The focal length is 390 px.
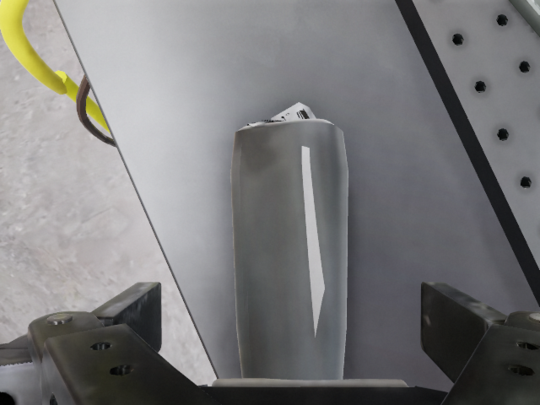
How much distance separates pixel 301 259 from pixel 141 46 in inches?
5.09

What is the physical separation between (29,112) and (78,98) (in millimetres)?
813

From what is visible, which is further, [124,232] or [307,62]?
[124,232]

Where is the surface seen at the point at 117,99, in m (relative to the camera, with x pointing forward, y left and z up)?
(0.187, 0.073, 0.049)

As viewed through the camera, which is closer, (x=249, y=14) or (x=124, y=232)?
(x=249, y=14)

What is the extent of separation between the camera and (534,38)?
0.634ft

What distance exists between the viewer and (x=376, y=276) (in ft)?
0.63

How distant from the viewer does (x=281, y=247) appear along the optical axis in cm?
14.7

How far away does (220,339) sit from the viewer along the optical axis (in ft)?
0.60

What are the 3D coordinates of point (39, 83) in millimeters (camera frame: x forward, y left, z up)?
(923, 543, 279)

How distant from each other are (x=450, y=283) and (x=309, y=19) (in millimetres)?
150

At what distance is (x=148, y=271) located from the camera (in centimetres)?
91.7

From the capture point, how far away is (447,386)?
192mm

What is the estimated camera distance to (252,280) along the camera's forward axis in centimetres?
15.2

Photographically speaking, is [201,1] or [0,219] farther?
[0,219]

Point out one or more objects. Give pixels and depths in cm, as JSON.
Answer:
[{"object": "dark cord", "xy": [82, 94], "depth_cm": 24.6}]

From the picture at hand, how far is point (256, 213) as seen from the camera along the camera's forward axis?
15.2cm

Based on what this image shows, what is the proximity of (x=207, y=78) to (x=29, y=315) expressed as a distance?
92.2 cm
